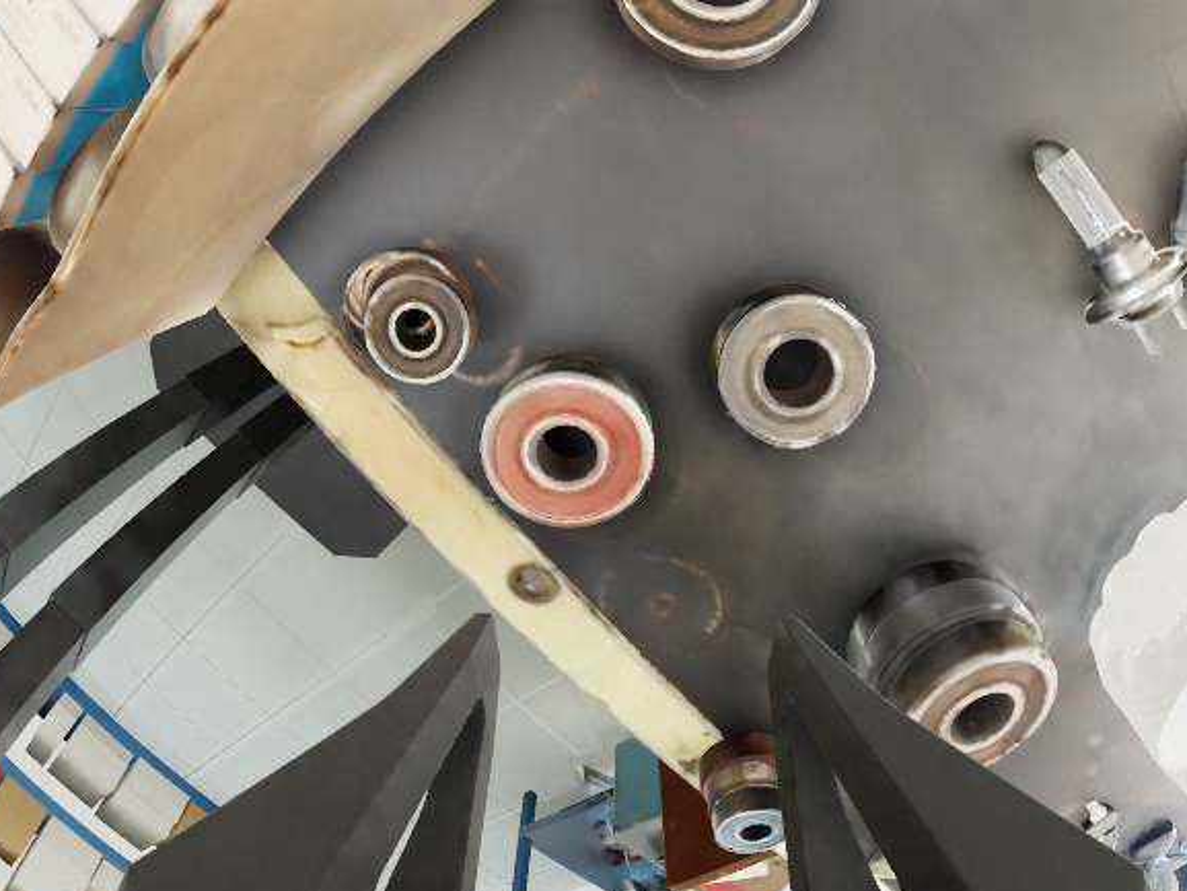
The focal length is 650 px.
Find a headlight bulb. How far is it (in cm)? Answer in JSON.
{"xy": [1138, 282], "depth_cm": 10.8}
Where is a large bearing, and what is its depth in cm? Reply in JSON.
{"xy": [879, 653], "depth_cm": 15.3}
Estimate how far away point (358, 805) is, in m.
0.054
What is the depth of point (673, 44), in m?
0.100
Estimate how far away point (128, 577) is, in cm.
42.9
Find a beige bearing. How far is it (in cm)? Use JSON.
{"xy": [762, 315], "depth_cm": 12.5}
